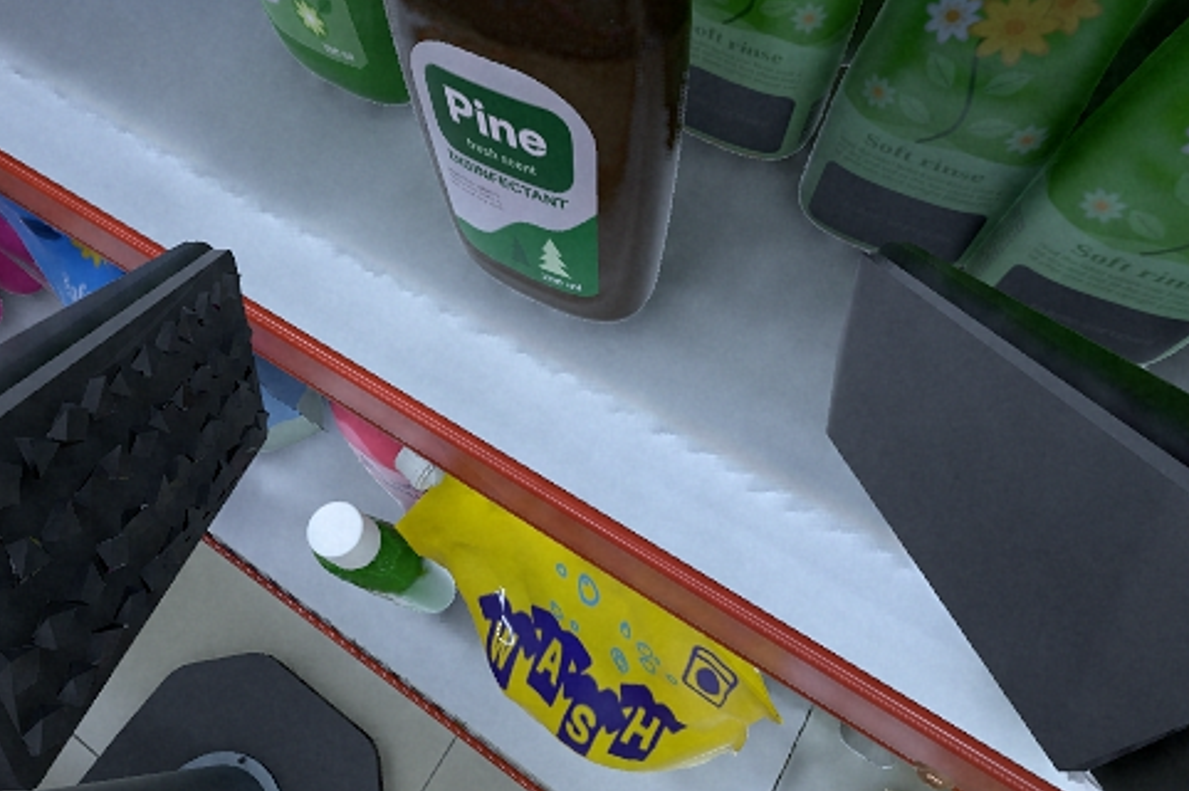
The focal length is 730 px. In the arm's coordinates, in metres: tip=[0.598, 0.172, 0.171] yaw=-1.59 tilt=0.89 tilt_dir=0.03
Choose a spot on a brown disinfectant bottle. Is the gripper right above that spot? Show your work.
Brown disinfectant bottle: pixel (596, 3)
Going straight down, the gripper lands at: (586, 615)
Gap right in the image ≈ 0.009 m
Gap up in the image ≈ 0.077 m
Image right, in the arm's axes = (cos(yaw), sin(yaw)) = (cos(-1.59), sin(-1.59)) = (-0.019, -1.000)
Image up, in the arm's axes = (-sin(yaw), cos(yaw)) = (1.000, -0.019)
Move = gap right · image right + gap up · image up = 0.009 · (-0.019, -1.000) + 0.077 · (1.000, -0.019) = (0.077, -0.010) m
New position = tip + move = (0.598, 0.172) + (0.077, -0.010) = (0.675, 0.162) m
Distance to move = √(0.077² + (-0.010)²) = 0.078 m
Lined up (within 0.02 m)? 0.078 ≥ 0.02, so no
